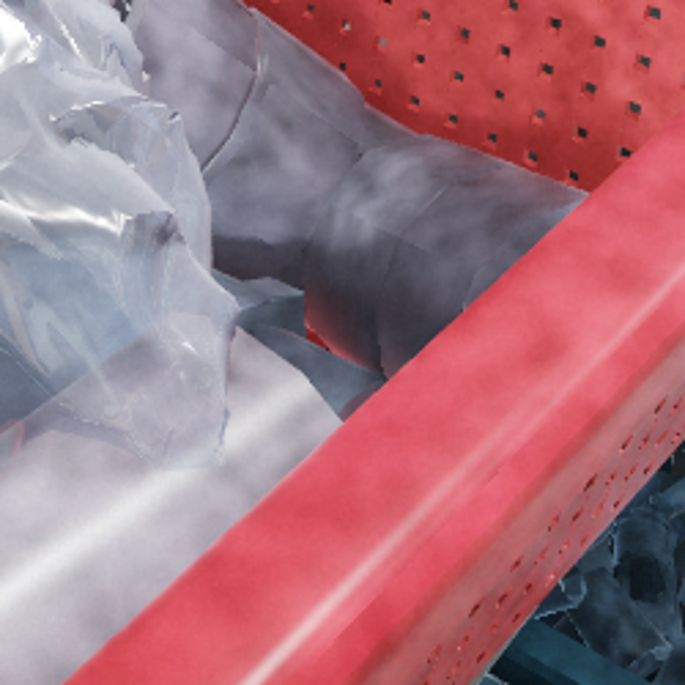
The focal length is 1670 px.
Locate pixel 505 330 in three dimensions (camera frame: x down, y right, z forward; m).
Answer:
(-0.001, 0.012, 0.123)

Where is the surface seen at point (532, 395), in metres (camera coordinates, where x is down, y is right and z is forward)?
(0.004, 0.013, 0.119)

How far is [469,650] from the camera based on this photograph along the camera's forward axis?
0.207 metres

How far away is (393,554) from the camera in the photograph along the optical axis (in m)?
0.110

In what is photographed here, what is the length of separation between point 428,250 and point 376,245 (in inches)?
0.49

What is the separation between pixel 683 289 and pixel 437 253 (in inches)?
3.87

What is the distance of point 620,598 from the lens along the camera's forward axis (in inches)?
28.85

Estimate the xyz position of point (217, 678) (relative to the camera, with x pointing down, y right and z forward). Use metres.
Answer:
(0.020, -0.008, 0.103)

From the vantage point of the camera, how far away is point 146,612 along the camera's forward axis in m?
0.108

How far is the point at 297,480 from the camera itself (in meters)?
0.114

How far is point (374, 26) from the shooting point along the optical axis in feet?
0.888

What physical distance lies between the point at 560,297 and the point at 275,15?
0.558 feet

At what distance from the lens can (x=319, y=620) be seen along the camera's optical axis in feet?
0.349

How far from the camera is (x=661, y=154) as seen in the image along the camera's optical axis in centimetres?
13.6

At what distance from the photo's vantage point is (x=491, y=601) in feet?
0.654
